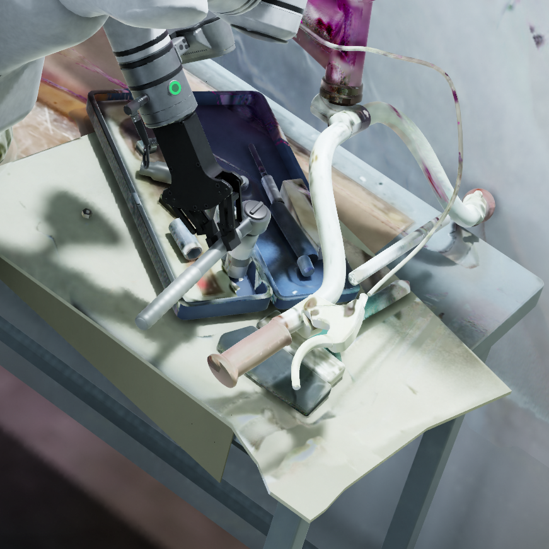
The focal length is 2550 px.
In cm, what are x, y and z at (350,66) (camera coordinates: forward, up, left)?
(261.7, 21.4, -7.8)

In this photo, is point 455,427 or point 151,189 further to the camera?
point 455,427

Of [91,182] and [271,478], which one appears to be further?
[91,182]

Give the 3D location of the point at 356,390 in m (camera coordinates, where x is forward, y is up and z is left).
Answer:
(2.610, -0.119, -0.084)

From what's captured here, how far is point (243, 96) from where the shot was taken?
113.49 inches

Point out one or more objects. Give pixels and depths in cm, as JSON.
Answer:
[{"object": "black handled driver", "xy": [299, 246], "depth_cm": 271.2}, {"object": "silver socket wrench", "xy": [182, 282], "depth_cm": 250.5}, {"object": "long silver socket", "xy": [178, 234], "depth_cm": 266.8}]

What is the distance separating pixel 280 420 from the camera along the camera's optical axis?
8.388ft

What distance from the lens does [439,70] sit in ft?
8.594

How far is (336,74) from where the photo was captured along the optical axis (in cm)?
262.1

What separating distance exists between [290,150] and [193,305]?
29.3 centimetres

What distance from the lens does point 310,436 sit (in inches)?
100.38

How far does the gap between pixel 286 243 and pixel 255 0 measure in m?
0.524

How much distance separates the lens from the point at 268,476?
2.518 meters

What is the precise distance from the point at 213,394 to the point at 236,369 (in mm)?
87

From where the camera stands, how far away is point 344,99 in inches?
103.41

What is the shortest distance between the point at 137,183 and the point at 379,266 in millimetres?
298

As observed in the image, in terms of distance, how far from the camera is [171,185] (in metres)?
2.555
